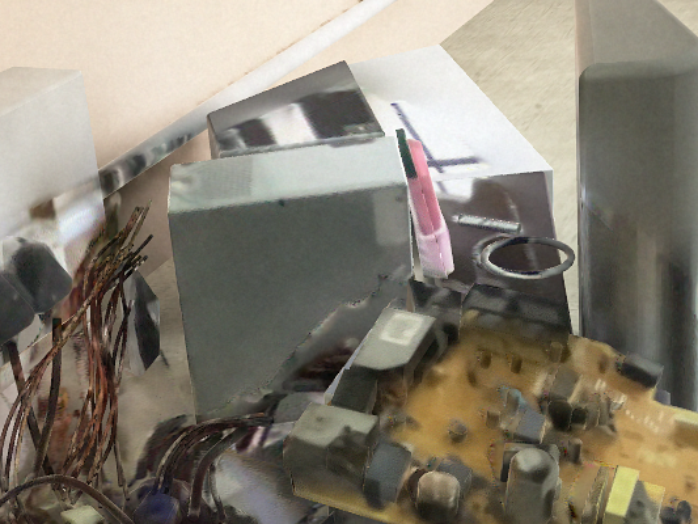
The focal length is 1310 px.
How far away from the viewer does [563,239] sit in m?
1.07

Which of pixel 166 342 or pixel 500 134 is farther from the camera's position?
pixel 500 134

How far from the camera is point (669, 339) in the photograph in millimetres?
717

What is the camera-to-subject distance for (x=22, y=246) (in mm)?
789

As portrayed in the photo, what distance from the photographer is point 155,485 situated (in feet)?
2.35

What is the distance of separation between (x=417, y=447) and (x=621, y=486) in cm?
10.4

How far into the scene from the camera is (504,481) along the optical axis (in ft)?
1.98

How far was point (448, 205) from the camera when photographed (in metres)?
0.97

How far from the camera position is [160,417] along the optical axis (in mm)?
856

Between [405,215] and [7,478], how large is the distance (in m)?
0.28

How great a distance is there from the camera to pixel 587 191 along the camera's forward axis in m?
0.68

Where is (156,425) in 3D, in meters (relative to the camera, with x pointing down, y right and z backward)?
(0.106, -0.125, -0.847)

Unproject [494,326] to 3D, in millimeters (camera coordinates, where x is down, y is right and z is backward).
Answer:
(34, 77, -698)

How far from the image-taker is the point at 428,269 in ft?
2.63

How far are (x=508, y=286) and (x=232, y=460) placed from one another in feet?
0.68

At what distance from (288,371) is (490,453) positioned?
22.8cm

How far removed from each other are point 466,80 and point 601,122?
597 millimetres

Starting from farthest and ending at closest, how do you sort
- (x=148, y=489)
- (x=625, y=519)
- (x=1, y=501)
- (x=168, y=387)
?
(x=168, y=387) > (x=148, y=489) > (x=1, y=501) > (x=625, y=519)

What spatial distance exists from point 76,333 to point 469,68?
713 mm

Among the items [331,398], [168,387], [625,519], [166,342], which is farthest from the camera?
[166,342]

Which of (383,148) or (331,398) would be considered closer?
(331,398)

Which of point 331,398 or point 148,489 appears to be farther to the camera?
point 148,489

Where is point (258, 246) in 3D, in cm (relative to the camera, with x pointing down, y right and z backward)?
(-0.9, -5.4, -78.4)
